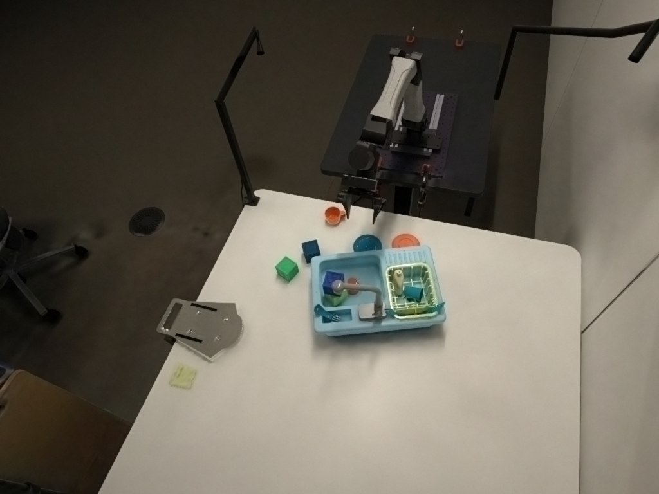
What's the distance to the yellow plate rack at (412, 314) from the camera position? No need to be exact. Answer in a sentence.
The yellow plate rack at (412, 314) has a depth from the camera of 1.3 m.
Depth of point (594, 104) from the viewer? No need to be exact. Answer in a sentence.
The depth of point (594, 104) is 1.7 m.
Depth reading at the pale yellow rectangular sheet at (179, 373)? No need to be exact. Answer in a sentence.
The distance from the camera to the pale yellow rectangular sheet at (179, 373) is 1.3 m.
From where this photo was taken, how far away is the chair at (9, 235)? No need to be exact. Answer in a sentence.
From the viewpoint of this photo, the chair at (9, 235) is 2.2 m away.
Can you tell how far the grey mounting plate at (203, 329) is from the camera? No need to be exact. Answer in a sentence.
The grey mounting plate at (203, 329) sits 1.4 m from the camera.
